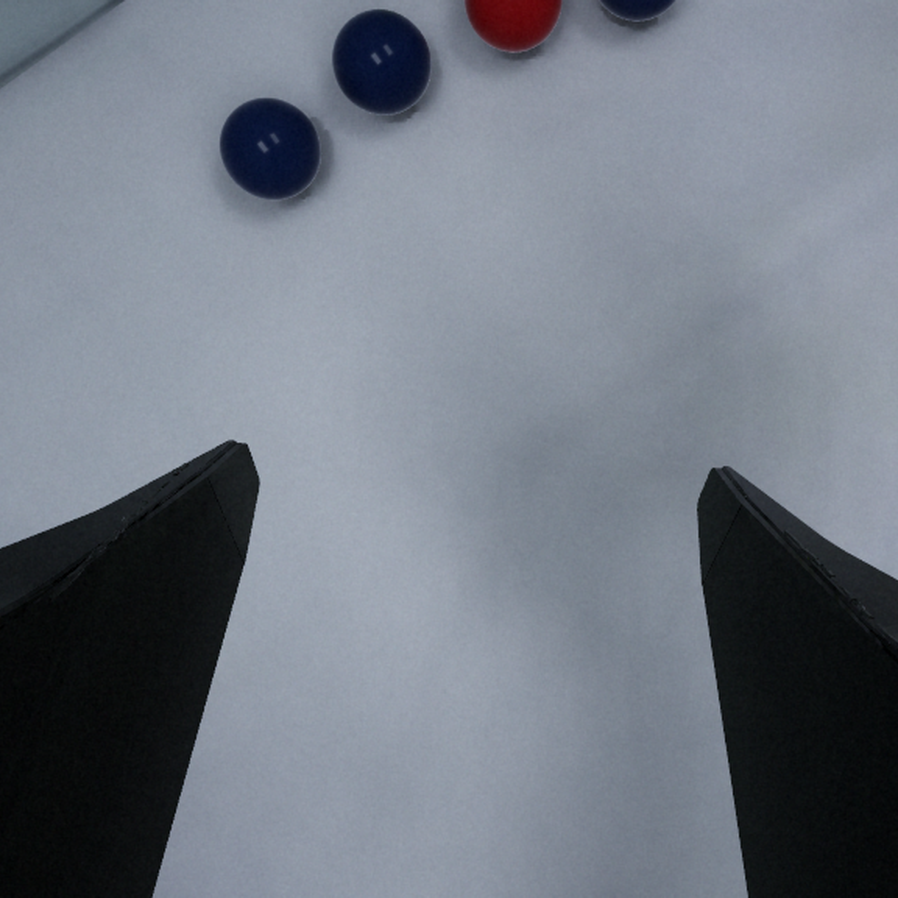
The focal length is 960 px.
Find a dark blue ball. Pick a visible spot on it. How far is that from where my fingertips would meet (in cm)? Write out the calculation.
Where the fingertips would meet: at (479, 445), depth ≈ 14.4 cm
Dark blue ball: at (368, 72), depth ≈ 31.4 cm
Ahead = object depth - fingertip depth = 31.4 - 14.4 = 17.0 cm
Right of the fingertips ≈ -4.7 cm
Down from the fingertips ≈ -12.3 cm
Total distance = √(ahead² + right² + down²) = √(17.0² + (-4.7)² + (-12.3)²) = 21.5 cm
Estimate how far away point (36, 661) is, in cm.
8.5
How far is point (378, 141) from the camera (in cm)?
34.7
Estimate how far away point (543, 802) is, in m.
0.364
